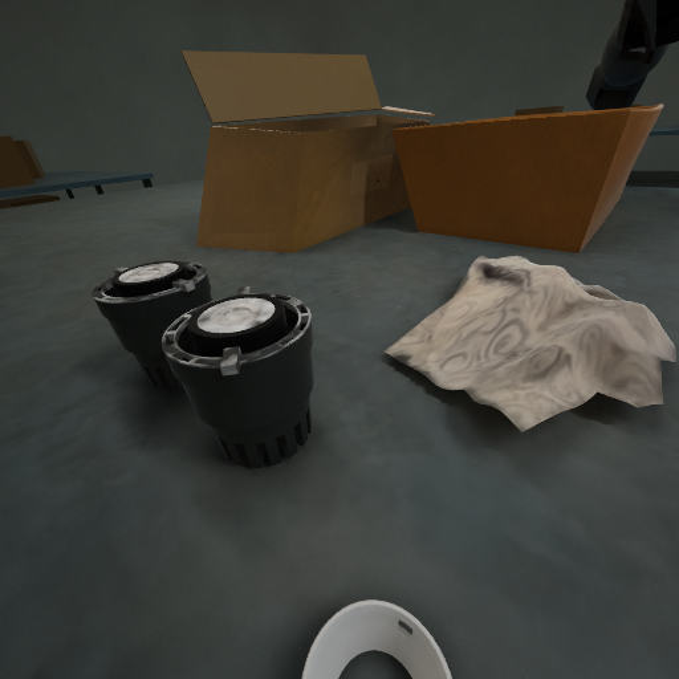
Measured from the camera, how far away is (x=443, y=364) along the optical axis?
0.677 feet

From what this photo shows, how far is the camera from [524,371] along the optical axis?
0.580 ft

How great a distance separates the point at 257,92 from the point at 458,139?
1.052 feet

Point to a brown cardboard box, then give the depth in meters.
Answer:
(316, 196), 0.452 meters

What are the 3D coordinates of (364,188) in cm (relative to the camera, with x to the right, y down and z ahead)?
(4.0, -24.4, 52.9)

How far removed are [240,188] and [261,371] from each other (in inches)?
16.71

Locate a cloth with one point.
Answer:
(527,345)

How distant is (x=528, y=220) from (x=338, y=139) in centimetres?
27.1

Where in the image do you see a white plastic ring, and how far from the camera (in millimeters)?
(352,622), 97 millimeters

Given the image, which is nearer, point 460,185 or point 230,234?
point 460,185

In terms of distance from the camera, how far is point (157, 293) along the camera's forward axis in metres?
0.180

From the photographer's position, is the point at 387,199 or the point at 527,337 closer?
the point at 527,337

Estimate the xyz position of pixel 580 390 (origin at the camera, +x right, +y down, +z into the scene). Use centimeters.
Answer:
(12.3, 2.6, 16.7)

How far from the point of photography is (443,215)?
46.8 cm

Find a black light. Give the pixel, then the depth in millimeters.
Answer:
(267,386), 129 millimeters

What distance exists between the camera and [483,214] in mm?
431

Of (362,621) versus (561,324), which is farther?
(561,324)

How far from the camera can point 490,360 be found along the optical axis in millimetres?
203

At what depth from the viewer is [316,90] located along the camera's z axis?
55.8cm

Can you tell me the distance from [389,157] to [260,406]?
54.7 cm

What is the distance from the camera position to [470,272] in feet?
0.967
